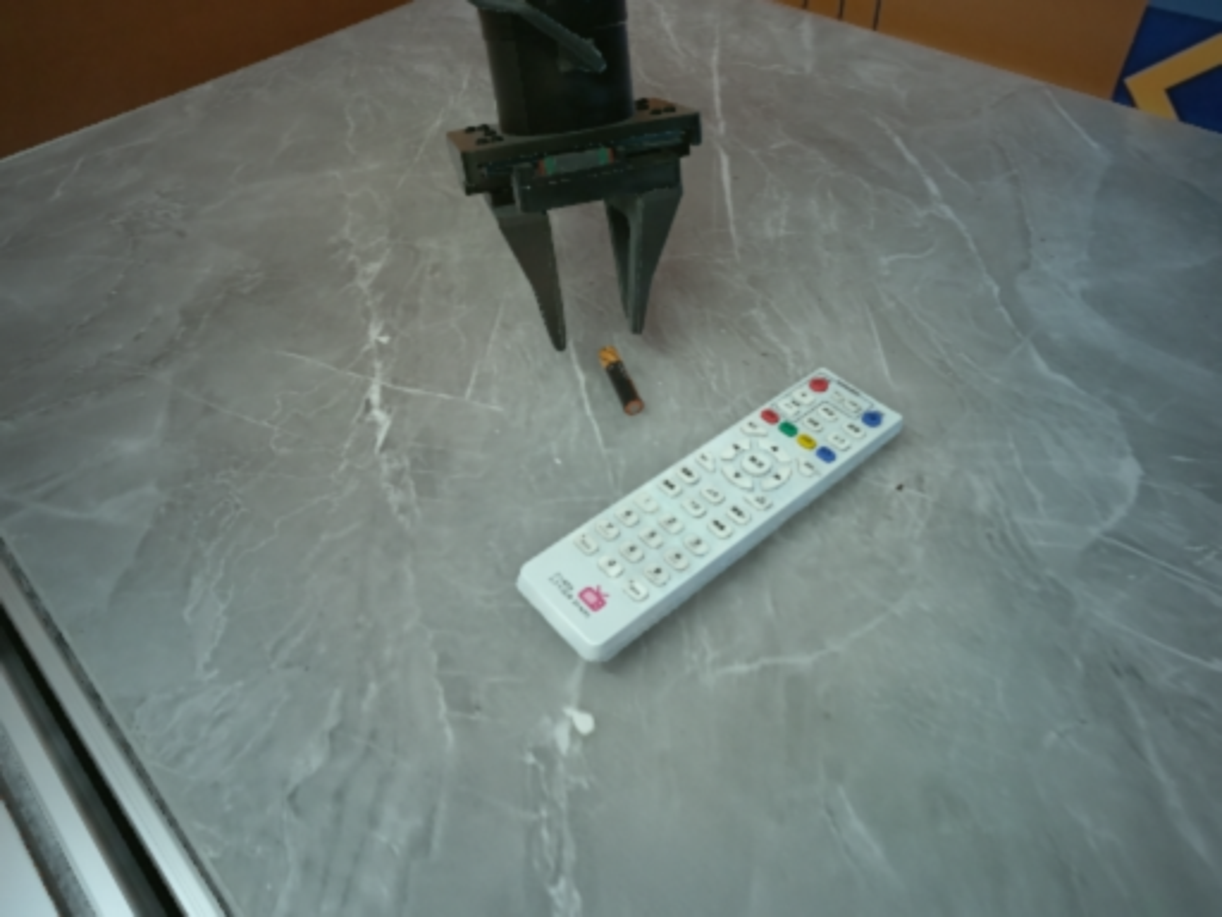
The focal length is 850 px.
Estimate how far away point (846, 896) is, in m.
0.266
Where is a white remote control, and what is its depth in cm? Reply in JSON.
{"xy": [628, 579], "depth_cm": 32.1}
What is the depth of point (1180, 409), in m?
0.397
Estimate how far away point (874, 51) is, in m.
0.682
